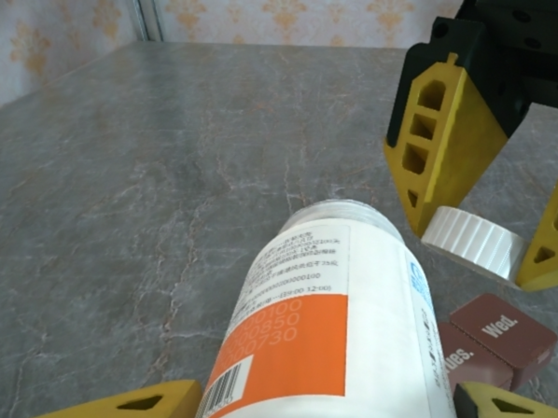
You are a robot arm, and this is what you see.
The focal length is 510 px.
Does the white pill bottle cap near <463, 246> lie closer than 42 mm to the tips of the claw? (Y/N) N
